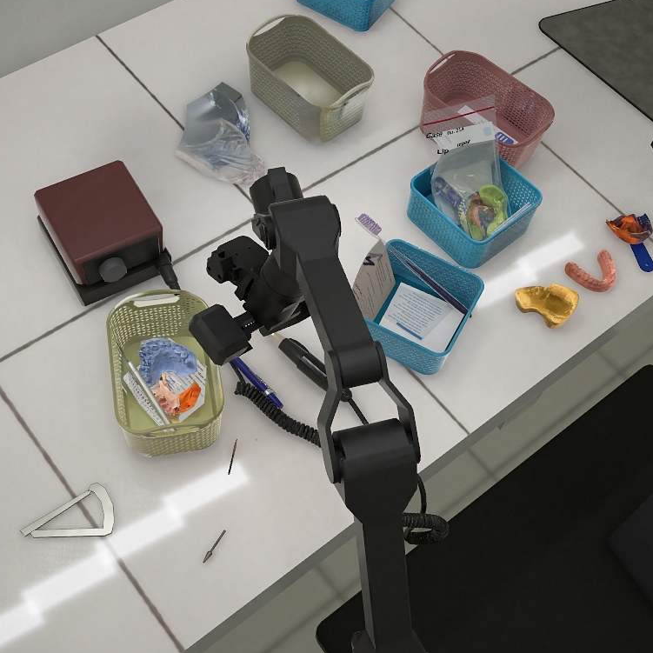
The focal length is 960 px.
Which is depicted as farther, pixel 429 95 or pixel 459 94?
pixel 459 94

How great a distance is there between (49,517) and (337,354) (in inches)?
19.33

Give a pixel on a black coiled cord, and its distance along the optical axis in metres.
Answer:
(287, 423), 1.218 metres

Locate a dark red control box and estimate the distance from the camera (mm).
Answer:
[89,237], 1249 mm

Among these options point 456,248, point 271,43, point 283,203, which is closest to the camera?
point 283,203

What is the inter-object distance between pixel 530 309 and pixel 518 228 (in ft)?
0.41

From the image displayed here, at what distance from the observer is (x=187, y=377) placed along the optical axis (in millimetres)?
1253

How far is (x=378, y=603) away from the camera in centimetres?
91.6

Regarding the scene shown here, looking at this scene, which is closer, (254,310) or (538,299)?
(254,310)

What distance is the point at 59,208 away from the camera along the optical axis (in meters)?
1.27

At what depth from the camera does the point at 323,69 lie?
5.083 ft

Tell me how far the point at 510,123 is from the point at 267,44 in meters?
0.40

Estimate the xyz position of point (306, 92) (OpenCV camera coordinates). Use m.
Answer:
(-0.032, -0.373, 1.536)

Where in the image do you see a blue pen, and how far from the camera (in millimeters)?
(259, 383), 1249 millimeters

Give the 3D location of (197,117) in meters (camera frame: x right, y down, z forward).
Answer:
(-0.197, -0.319, 1.473)

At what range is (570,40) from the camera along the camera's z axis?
5.407 ft

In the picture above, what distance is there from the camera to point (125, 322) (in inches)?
48.76

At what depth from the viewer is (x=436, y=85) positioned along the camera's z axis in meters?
1.50

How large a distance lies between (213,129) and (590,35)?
690 millimetres

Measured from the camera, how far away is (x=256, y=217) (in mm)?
1006
